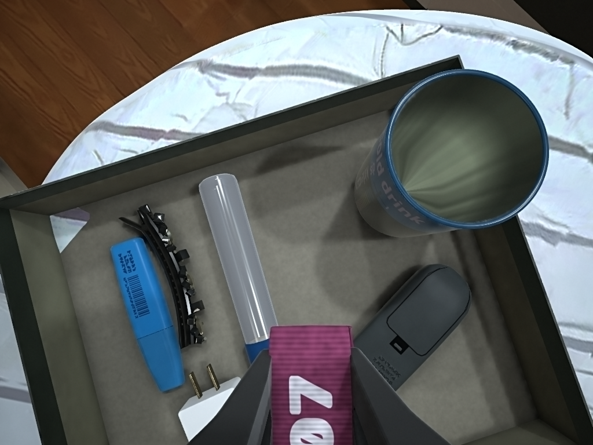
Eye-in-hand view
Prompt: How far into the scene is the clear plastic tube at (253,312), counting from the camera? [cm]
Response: about 24.5 centimeters

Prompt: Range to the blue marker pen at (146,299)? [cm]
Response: about 25.6 centimeters

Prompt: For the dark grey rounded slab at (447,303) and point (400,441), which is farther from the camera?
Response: the dark grey rounded slab at (447,303)

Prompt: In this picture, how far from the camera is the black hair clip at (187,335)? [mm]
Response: about 256 millimeters

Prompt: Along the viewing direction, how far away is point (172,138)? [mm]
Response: about 281 millimeters

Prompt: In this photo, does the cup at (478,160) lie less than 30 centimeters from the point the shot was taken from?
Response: yes

